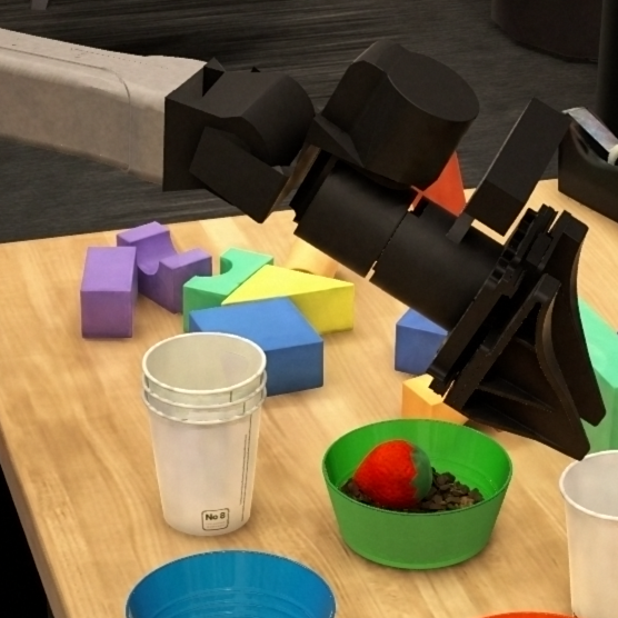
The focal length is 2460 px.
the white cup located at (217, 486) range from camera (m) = 1.54
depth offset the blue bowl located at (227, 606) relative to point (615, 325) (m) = -0.36
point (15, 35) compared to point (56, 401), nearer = point (15, 35)
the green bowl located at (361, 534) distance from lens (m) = 1.52
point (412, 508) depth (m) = 1.56
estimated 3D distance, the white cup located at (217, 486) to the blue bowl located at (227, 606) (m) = 0.10
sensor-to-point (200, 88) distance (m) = 1.39
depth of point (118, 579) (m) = 1.52
